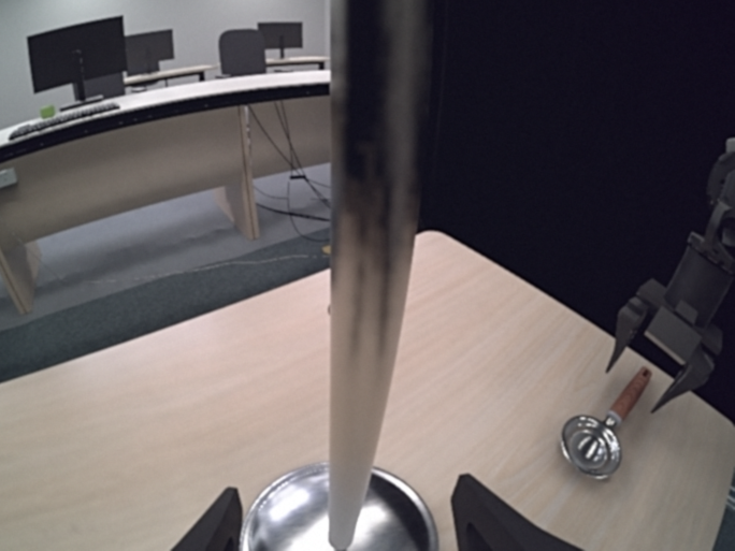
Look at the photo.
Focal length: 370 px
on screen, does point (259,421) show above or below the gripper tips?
above
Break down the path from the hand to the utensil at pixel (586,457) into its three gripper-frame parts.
right 24.0 centimeters, then down 16.3 centimeters, then forward 11.4 centimeters
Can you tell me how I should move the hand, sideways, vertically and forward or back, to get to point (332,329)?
left 0.5 centimeters, then up 5.3 centimeters, then forward 1.1 centimeters
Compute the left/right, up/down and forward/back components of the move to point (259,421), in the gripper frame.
left 6.5 centimeters, then down 14.4 centimeters, then forward 18.8 centimeters
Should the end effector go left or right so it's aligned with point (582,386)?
right
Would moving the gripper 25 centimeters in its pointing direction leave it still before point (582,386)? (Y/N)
N
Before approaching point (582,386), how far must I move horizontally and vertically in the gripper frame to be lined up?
right 28.1 centimeters, then down 14.0 centimeters
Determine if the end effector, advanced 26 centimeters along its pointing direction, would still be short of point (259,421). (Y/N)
N
